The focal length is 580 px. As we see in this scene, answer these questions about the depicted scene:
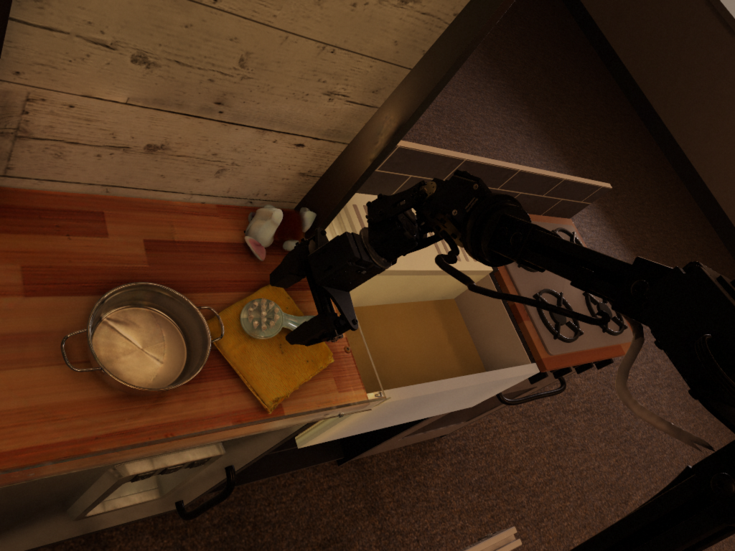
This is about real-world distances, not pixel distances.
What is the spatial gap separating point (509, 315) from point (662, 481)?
1.32 metres

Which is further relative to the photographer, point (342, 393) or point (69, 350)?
point (342, 393)

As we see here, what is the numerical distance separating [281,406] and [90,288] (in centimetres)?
19.5

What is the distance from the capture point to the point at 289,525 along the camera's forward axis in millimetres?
1042

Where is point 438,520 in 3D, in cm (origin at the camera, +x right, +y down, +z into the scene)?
(15.2, 52.0, 123.9)

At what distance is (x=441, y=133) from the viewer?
214.3cm

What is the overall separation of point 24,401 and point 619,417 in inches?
71.52

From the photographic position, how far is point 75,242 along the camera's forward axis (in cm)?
50.5

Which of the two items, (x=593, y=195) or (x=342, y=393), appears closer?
(x=342, y=393)

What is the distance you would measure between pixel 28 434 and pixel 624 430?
180.5 cm

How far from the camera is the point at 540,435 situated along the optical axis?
1581 mm

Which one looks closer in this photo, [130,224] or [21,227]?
[21,227]

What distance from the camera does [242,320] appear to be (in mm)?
544

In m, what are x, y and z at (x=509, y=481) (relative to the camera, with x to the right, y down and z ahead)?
(0.345, 0.502, 1.421)

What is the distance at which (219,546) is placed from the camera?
37.60 inches

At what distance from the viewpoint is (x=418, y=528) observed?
1.20 metres

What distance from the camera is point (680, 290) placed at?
220 mm
